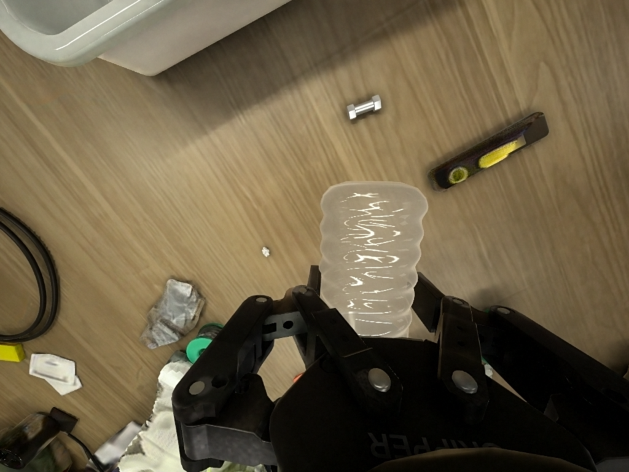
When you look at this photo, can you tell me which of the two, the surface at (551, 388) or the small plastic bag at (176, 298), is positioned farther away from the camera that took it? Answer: small plastic bag at (176, 298)
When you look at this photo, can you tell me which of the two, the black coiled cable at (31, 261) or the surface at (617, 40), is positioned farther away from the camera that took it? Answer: black coiled cable at (31, 261)
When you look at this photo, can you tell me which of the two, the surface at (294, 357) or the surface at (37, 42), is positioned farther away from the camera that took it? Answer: surface at (294, 357)
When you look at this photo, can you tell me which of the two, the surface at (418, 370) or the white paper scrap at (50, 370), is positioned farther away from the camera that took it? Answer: white paper scrap at (50, 370)
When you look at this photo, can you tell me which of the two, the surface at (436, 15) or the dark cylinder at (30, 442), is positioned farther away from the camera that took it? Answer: dark cylinder at (30, 442)
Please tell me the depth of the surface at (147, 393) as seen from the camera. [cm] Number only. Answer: 35.0
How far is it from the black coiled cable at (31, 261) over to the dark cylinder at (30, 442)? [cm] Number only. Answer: 29.1
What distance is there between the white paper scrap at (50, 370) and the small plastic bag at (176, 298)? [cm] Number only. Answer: 25.1
